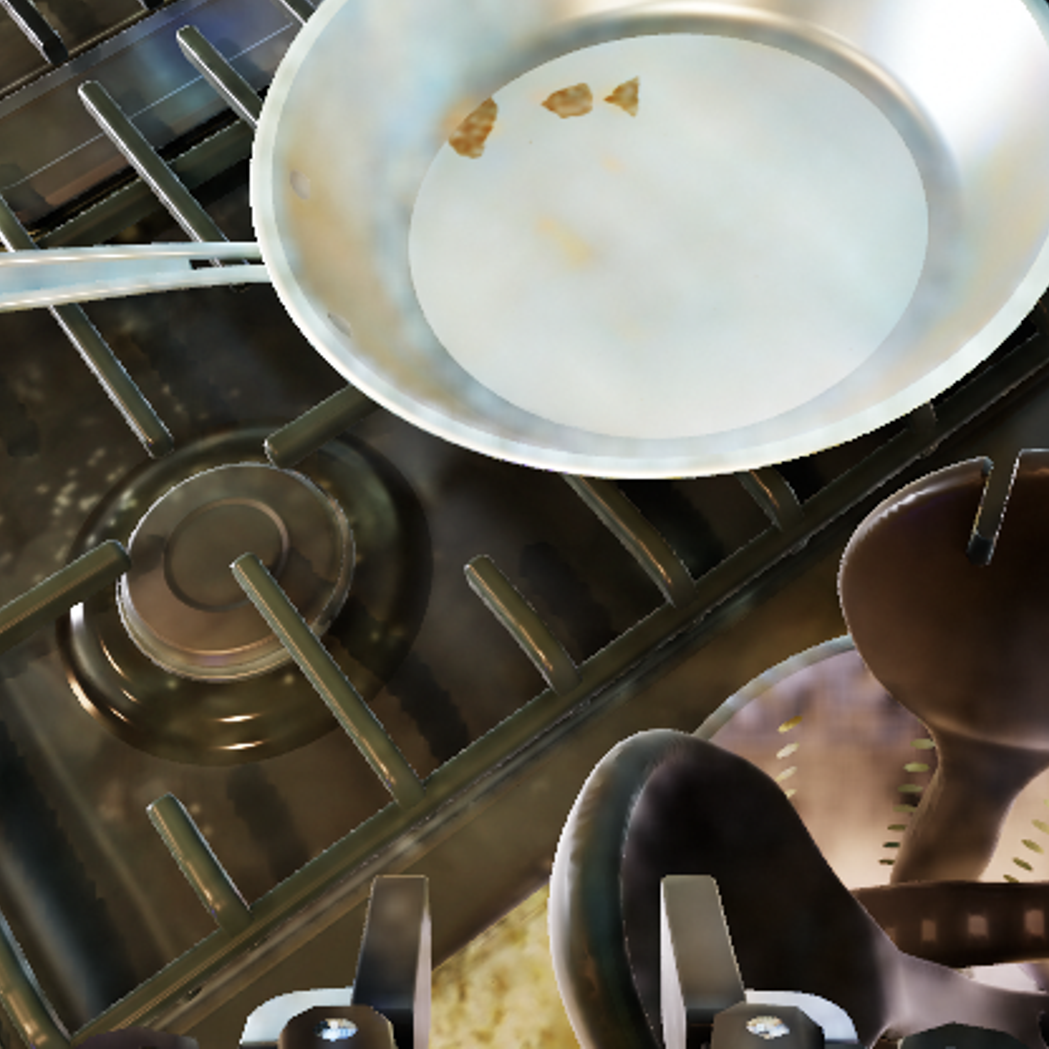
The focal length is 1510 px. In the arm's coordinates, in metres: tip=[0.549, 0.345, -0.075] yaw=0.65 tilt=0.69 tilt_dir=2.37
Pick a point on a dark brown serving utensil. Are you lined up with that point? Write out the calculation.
Dark brown serving utensil: at (1027, 644)
Spot straight below the gripper: (555, 971)
Offset right in the image ≈ 0.075 m
Offset up in the image ≈ 0.051 m
Image right, in the arm's axes = (cos(yaw), sin(yaw)) = (cos(0.65), sin(0.65)) = (0.796, 0.605)
Image up, in the arm's axes = (-sin(yaw), cos(yaw)) = (-0.605, 0.796)
Move = offset right * image right + offset up * image up = 0.075 * (0.796, 0.605) + 0.051 * (-0.605, 0.796) = (0.029, 0.086) m
Target = tip + move = (0.549, 0.345) + (0.029, 0.086) = (0.578, 0.431) m
Length of the move = sqrt(0.029^2 + 0.086^2) = 0.091 m
Lined up (within 0.02 m)? 0.091 >= 0.02, so no
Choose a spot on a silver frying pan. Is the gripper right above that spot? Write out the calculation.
Silver frying pan: at (853, 180)
Spot straight below the gripper: (555, 971)
Offset right in the image ≈ 0.089 m
Offset up in the image ≈ 0.308 m
Image right, in the arm's axes = (cos(yaw), sin(yaw)) = (cos(0.65), sin(0.65)) = (0.796, 0.605)
Image up, in the arm's axes = (-sin(yaw), cos(yaw)) = (-0.605, 0.796)
Move = offset right * image right + offset up * image up = 0.089 * (0.796, 0.605) + 0.308 * (-0.605, 0.796) = (-0.115, 0.299) m
Target = tip + move = (0.549, 0.345) + (-0.115, 0.299) = (0.434, 0.644) m
Length of the move = sqrt((-0.115)^2 + 0.299^2) = 0.320 m
Lined up (within 0.02 m)? 0.320 >= 0.02, so no
